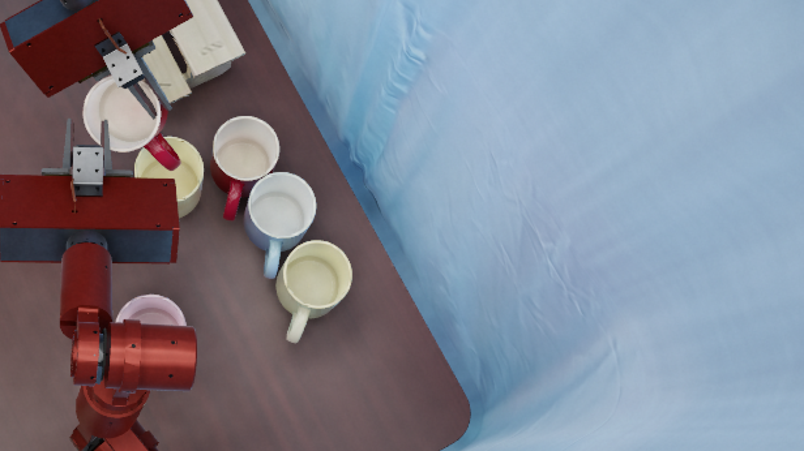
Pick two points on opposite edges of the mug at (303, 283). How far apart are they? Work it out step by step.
True size ≈ 7.8 cm
Opposite edges: (283, 264), (330, 310)
Size in pixels = √((330 − 283)² + (310 − 264)²) = 66 px
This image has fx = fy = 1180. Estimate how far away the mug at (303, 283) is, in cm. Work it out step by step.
Depth = focal length × true size ÷ size in pixels = 1180 × 7.8 ÷ 66 = 139.5 cm
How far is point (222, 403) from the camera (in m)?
1.431
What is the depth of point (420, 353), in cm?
147.2
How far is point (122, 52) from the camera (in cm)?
112.1
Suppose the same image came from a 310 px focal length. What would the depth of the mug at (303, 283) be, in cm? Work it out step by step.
Depth = focal length × true size ÷ size in pixels = 310 × 7.8 ÷ 66 = 36.6 cm
